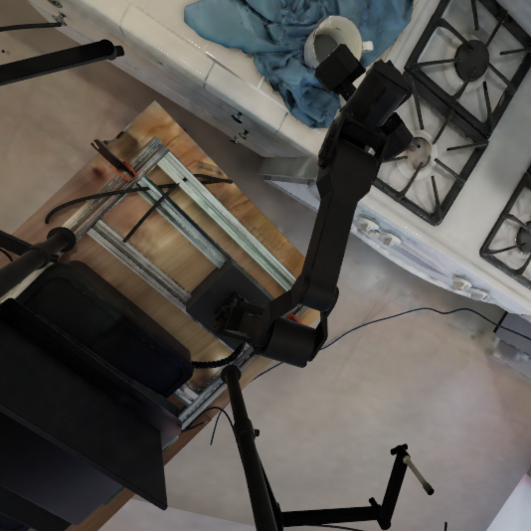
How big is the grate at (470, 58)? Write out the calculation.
True size: about 23.1 cm
Opposite edges: (444, 103), (501, 6)
Size in the image = sqrt((501 - 444)^2 + (103 - 6)^2) = 113 px
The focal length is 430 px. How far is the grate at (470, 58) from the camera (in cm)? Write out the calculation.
Distance = focal length * true size / size in the image = 430 * 23.1 / 113 = 87.9 cm
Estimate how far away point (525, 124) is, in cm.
102.3
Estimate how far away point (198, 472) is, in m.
2.081
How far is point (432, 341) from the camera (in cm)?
225.3
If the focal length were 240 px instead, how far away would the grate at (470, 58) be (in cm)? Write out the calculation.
Distance = focal length * true size / size in the image = 240 * 23.1 / 113 = 49.1 cm
